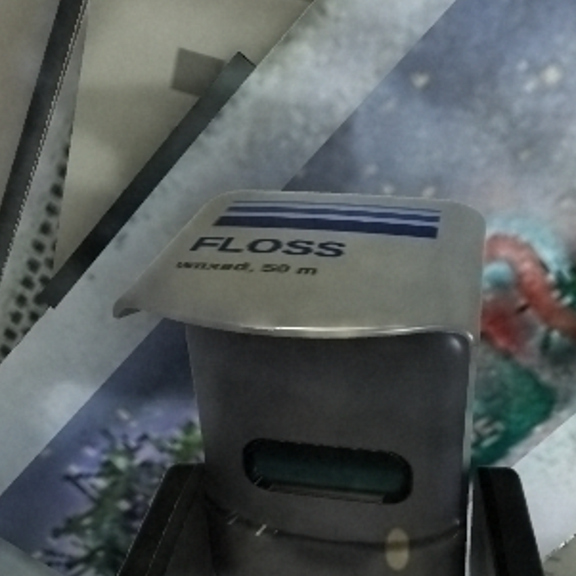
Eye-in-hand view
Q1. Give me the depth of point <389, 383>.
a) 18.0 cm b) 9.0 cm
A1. b)

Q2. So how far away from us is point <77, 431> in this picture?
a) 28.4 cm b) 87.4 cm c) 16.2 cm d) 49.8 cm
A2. c)

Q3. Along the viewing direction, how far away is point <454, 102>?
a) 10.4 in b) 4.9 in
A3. b)

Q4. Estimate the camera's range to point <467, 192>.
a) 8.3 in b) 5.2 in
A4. b)

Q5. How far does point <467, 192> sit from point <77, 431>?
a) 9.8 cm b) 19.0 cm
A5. a)

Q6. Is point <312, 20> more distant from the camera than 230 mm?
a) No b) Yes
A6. a)

